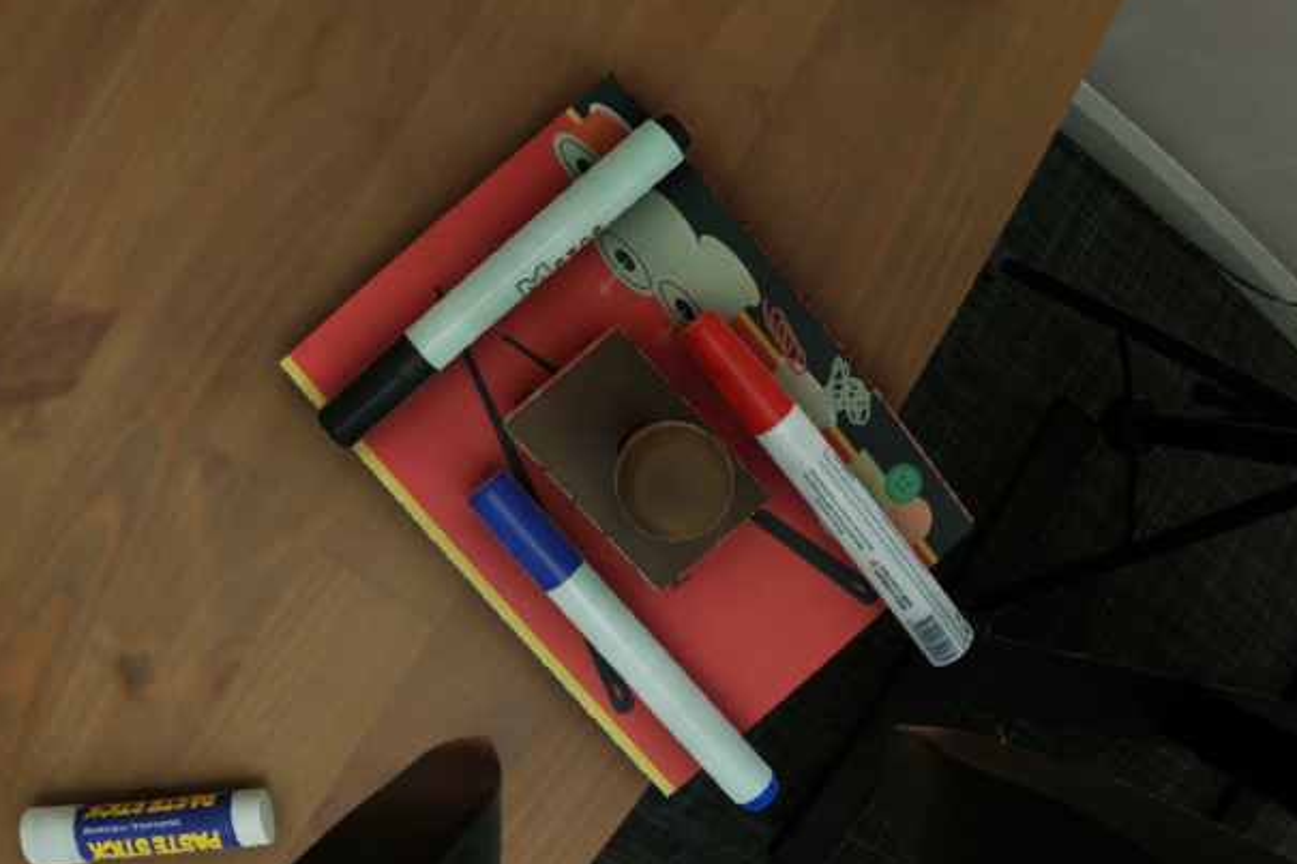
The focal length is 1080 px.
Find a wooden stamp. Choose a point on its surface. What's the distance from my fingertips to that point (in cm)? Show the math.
Where the fingertips would meet: at (705, 779), depth ≈ 14.8 cm
Wooden stamp: at (620, 479), depth ≈ 23.7 cm
Ahead = object depth - fingertip depth = 23.7 - 14.8 = 8.9 cm
Right of the fingertips ≈ -0.3 cm
Down from the fingertips ≈ -4.0 cm
Straight-line distance = √(ahead² + right² + down²) = √(8.9² + (-0.3)² + (-4.0)²) = 9.8 cm
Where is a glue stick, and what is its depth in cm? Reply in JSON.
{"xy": [254, 820], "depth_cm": 31.1}
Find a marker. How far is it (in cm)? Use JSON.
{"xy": [815, 462], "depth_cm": 29.5}
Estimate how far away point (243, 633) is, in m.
0.325
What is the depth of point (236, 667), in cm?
32.6
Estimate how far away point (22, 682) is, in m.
0.326
